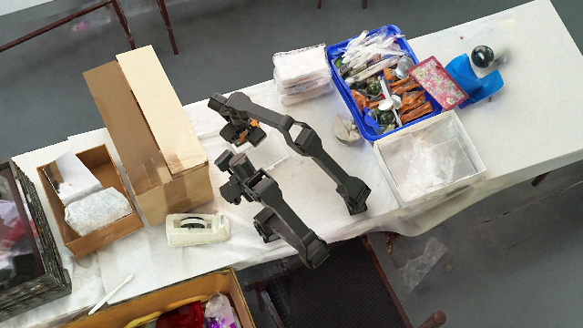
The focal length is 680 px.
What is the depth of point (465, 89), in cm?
248.8
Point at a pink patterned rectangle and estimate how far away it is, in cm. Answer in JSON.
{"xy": [444, 88], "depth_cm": 245.1}
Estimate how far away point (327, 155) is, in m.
2.16
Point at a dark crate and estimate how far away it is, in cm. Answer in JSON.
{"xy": [44, 283], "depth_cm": 209.9}
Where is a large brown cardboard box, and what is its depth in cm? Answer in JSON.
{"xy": [158, 164], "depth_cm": 207.8}
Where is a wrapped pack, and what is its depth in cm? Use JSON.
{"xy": [296, 72], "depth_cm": 238.7}
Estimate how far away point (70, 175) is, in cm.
216.5
